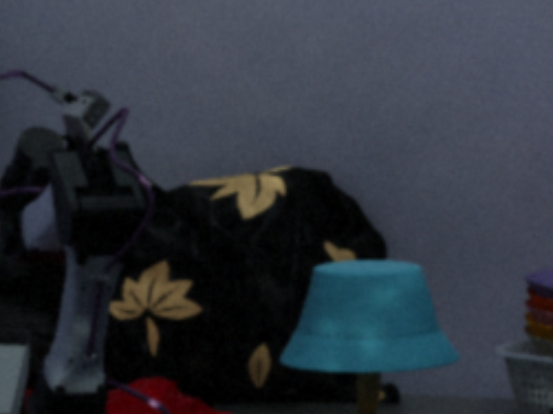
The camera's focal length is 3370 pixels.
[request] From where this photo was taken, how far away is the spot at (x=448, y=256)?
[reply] About 4.77 m
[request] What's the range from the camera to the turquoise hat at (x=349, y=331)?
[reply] About 4.31 m
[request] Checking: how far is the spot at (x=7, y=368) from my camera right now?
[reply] About 3.32 m
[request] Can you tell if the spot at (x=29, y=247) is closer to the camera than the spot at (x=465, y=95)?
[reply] Yes
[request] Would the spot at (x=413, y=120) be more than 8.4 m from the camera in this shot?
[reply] No
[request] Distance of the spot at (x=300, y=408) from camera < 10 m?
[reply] Yes
